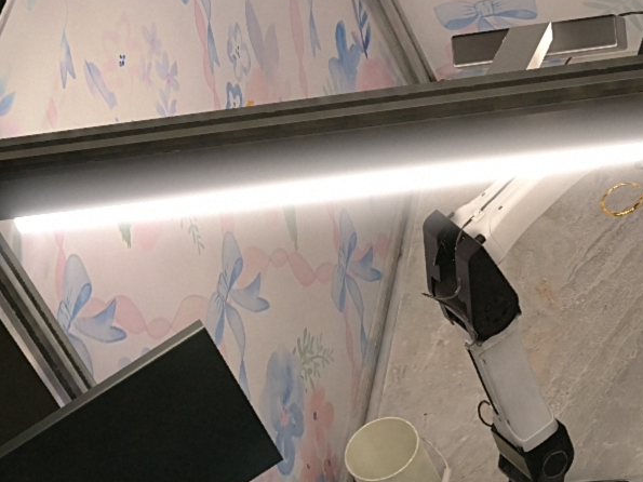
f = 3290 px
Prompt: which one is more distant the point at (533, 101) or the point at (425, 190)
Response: The point at (425, 190)

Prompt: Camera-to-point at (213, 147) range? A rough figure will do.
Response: 10 ft

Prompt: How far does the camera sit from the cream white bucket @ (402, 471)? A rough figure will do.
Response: 13 ft

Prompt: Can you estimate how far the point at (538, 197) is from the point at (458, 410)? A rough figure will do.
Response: 2 ft

